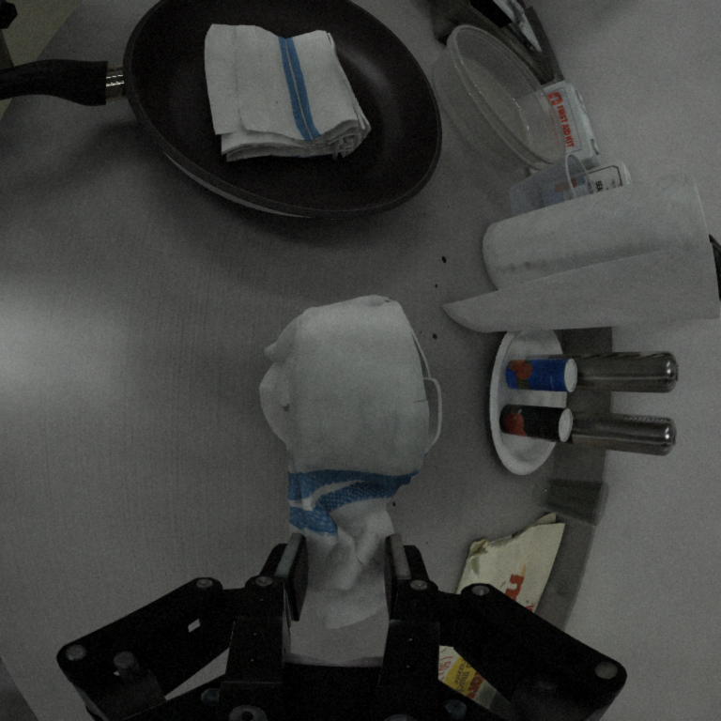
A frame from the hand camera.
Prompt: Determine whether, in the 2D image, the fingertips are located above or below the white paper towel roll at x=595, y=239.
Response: Below

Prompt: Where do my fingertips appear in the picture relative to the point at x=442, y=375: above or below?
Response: Below

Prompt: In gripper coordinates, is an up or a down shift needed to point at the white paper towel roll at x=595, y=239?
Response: Up

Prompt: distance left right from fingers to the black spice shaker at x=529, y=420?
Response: 0.213 m right

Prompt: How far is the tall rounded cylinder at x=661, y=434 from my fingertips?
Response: Around 0.400 m

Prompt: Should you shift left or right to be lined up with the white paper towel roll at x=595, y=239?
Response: Right

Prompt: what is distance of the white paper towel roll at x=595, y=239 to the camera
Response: Around 0.294 m

